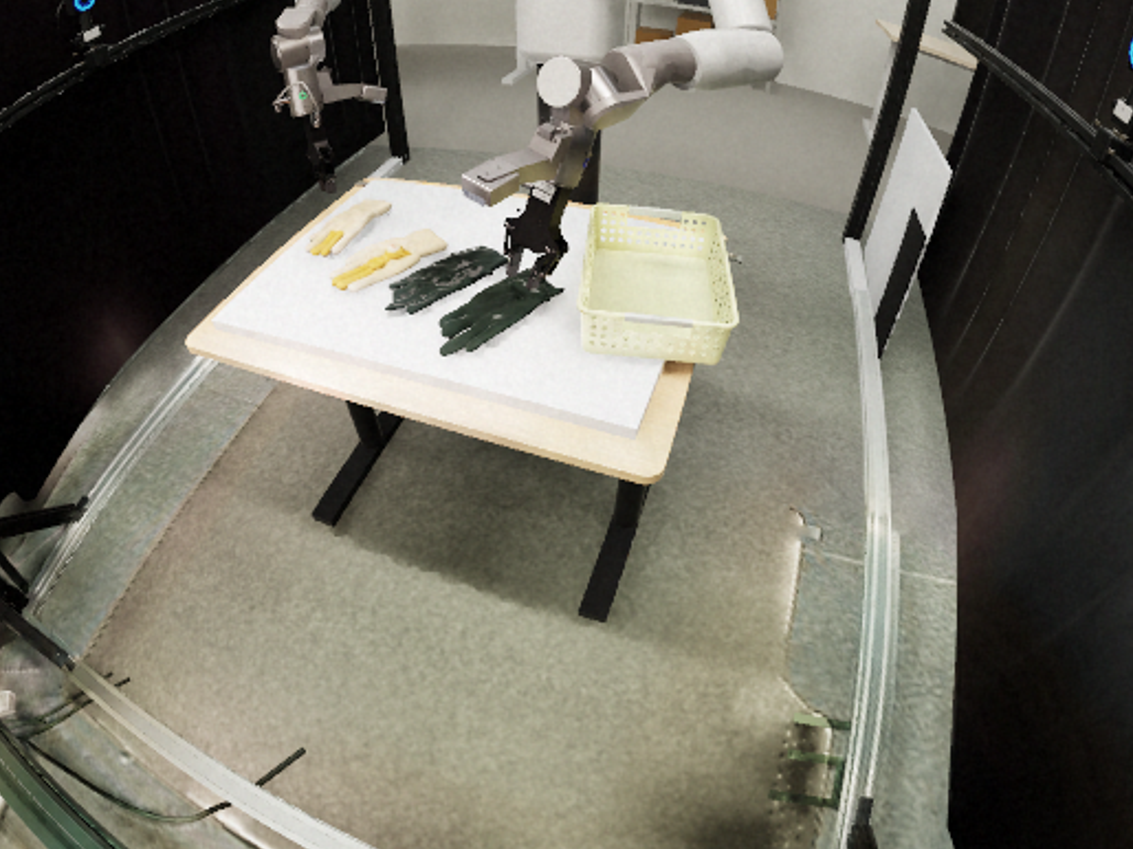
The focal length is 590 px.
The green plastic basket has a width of 209 mm.
